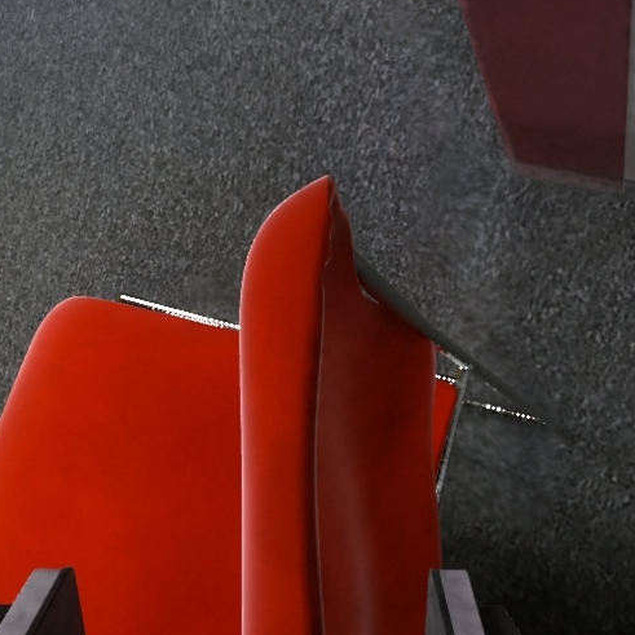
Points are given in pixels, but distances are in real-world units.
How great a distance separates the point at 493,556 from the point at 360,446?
577 mm

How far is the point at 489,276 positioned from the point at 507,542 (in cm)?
36.5

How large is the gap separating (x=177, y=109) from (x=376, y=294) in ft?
3.56

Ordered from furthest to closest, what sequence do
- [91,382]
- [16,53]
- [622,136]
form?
[16,53], [622,136], [91,382]

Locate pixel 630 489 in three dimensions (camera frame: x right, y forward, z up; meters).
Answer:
(0.383, 0.752, -0.211)

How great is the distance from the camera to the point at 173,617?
48.8 centimetres

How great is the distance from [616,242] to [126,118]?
3.228 feet

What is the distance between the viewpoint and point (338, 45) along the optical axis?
1.12 metres

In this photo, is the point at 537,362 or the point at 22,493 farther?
the point at 537,362

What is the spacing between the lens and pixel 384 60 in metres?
1.07

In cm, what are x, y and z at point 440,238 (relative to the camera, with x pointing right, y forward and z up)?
(18.6, 94.3, 11.9)

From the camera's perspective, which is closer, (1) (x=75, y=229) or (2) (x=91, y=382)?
(2) (x=91, y=382)

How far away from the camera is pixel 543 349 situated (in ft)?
2.75

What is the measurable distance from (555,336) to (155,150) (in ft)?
2.77

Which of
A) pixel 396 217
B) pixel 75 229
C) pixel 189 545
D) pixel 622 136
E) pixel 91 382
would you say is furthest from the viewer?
pixel 75 229

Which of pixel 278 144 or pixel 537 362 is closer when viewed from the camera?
pixel 537 362

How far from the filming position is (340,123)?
3.527ft

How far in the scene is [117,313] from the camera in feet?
1.85

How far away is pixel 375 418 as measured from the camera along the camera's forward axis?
13.23 inches

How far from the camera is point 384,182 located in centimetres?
100.8

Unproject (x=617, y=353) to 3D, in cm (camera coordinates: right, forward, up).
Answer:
(38.7, 79.7, -4.7)

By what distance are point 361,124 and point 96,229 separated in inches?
22.88

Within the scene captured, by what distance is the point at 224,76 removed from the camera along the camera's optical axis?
1.22m
